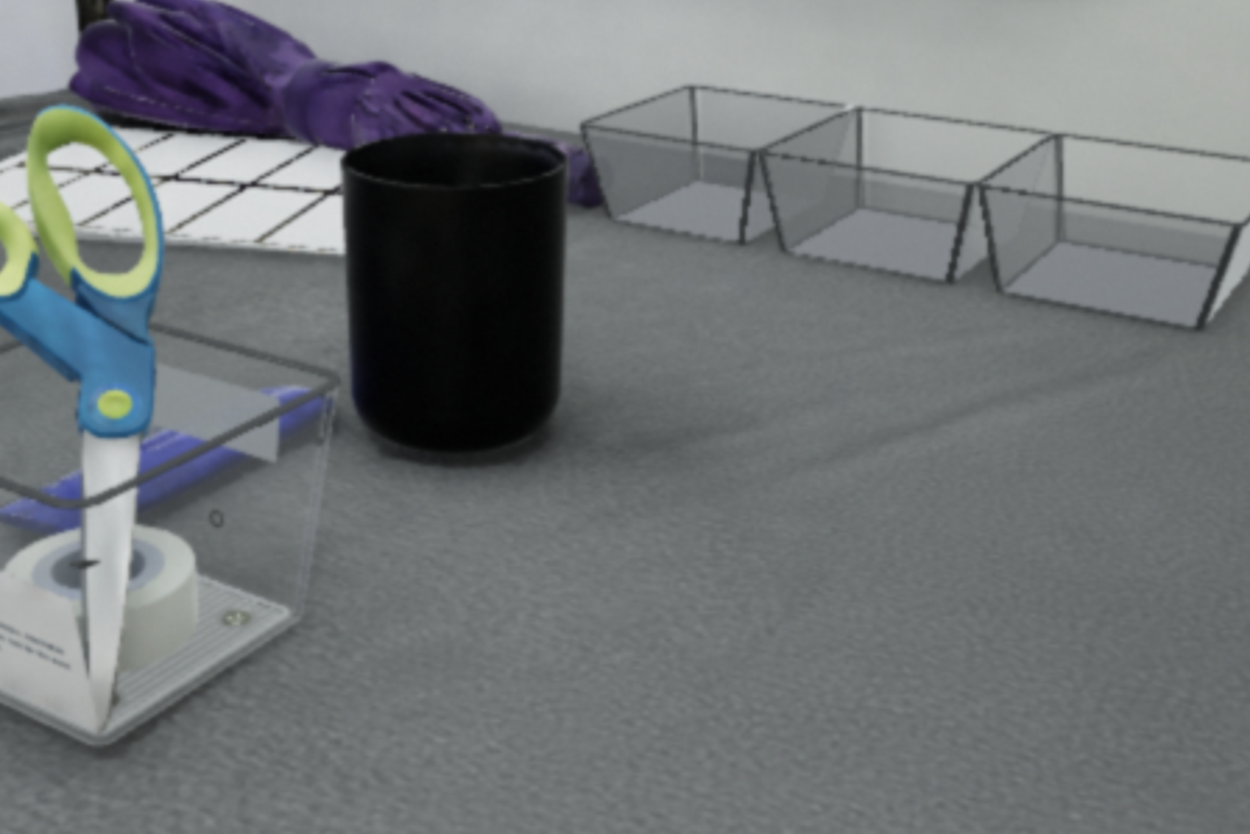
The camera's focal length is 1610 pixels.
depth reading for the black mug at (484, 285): 555 mm
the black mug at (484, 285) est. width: 78 mm
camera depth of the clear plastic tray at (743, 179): 812 mm
